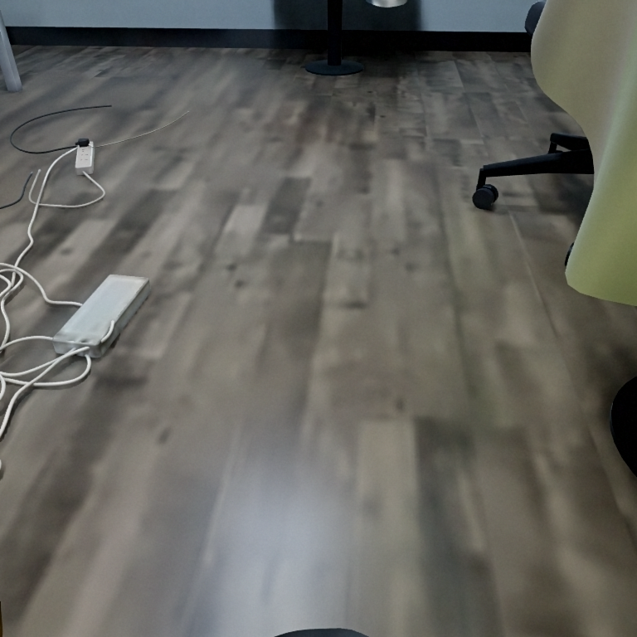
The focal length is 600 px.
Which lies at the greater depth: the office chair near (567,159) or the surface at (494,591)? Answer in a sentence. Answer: The office chair near (567,159), it's more distant.
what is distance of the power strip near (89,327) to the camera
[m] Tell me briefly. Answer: Roughly 1.223 m from the viewpoint.
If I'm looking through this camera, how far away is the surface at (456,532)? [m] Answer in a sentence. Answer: The depth is 0.869 m.
